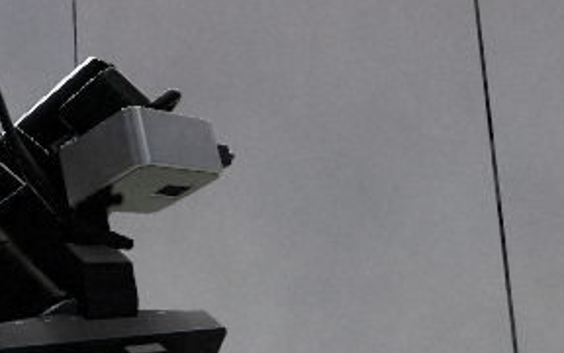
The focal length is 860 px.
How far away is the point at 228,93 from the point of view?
2.296ft

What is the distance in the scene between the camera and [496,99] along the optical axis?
55.5 centimetres

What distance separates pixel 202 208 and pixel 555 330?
1.002 feet

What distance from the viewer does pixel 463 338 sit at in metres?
0.558

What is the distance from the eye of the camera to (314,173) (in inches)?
25.26

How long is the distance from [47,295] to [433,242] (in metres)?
0.307

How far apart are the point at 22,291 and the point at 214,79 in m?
0.396

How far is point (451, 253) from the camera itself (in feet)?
1.862

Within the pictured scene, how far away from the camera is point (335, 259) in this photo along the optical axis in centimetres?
62.4

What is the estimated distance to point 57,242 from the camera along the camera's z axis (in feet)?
1.113

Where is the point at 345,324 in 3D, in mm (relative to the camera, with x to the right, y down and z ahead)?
(46, 105, 615)

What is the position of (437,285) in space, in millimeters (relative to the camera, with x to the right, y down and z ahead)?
(104, 73, 572)

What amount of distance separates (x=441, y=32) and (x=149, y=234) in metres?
0.307

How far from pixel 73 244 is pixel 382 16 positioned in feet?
1.123

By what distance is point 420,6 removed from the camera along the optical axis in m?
0.596

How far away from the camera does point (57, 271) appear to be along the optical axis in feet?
1.108

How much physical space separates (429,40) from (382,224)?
13.3cm

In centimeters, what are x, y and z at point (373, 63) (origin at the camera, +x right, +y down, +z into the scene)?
(6.6, -8.1, 61.7)
